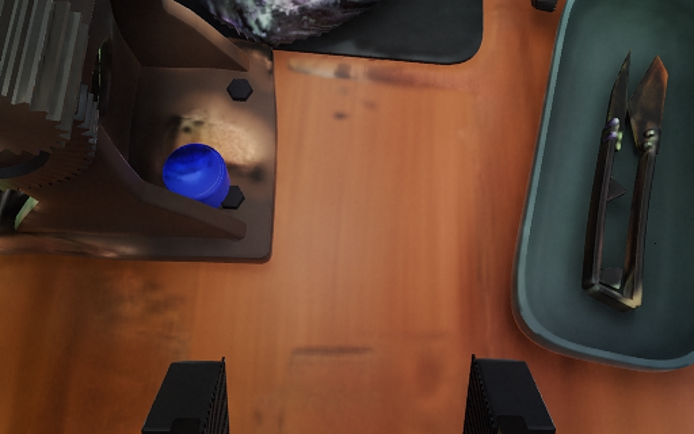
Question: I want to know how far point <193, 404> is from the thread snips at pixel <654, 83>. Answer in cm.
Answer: Point <193, 404> and the thread snips at pixel <654, 83> sit about 23.6cm from each other.

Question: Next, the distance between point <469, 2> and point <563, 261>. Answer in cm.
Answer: The real-world distance between point <469, 2> and point <563, 261> is approximately 11.9cm.

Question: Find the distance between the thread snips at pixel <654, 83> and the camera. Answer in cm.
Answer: From the viewpoint of this photo, the thread snips at pixel <654, 83> is 26.8cm away.

